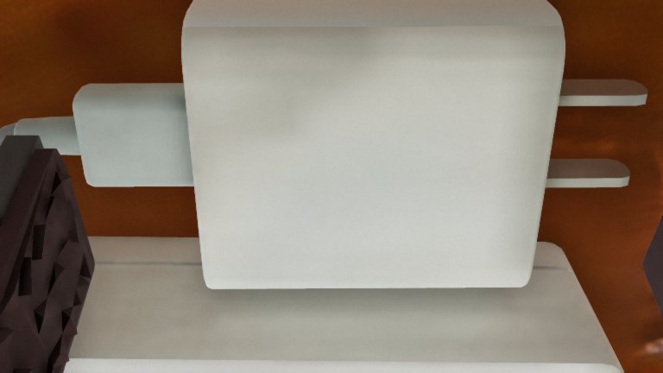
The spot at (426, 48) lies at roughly 8.8 cm from the camera.
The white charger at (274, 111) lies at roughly 9.1 cm from the camera.
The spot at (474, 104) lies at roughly 9.0 cm from the camera.
